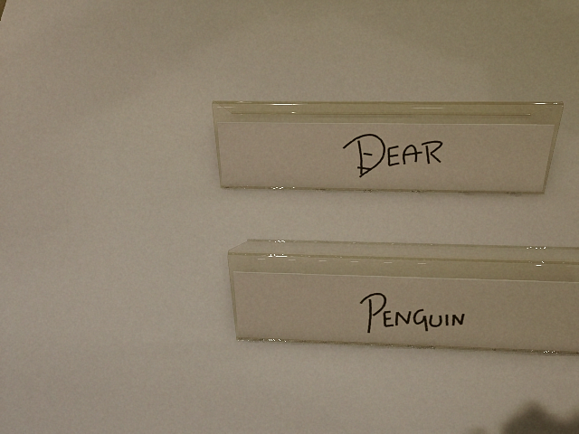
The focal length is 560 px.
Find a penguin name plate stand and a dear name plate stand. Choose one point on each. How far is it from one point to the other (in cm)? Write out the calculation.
Penguin name plate stand: pixel (360, 290), depth ≈ 28.1 cm
Dear name plate stand: pixel (516, 155), depth ≈ 32.3 cm
Offset across the image ≈ 12.1 cm
Depth offset = 32.3 − 28.1 = 4.2 cm
Distance = √(offset across the image² + depth offset²) = √(12.1² + 4.2²) = 12.8 cm
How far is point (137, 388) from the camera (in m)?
0.30
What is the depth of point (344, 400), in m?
0.29
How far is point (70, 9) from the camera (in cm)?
44.8
